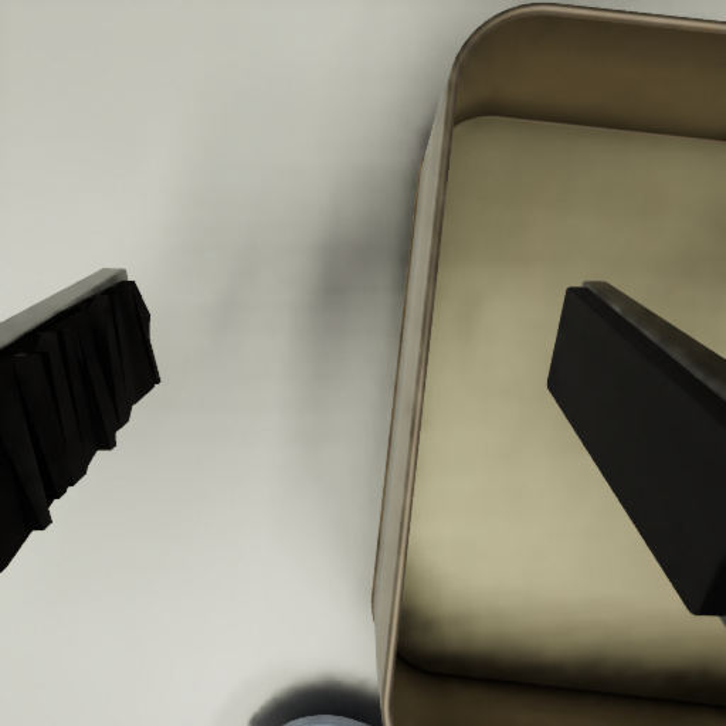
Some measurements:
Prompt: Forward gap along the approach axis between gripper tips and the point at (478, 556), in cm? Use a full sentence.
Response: The axial distance from the jaws to the point at (478, 556) is 4 centimeters.

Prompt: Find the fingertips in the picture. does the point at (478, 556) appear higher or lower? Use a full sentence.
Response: The point at (478, 556) is lower in the picture.

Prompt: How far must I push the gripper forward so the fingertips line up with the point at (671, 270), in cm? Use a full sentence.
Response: The along-axis distance from the fingertips to the point at (671, 270) works out to 8 centimeters.

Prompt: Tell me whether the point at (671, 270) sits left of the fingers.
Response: No.

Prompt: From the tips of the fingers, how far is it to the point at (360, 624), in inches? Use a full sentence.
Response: Measured from the fingertips, the point at (360, 624) is 5 inches away.

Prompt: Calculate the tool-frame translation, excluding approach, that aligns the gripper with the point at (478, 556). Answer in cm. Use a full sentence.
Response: The alignment correction needed for the point at (478, 556) in the gripper's frame is 4 centimeters to the right and 9 centimeters down.

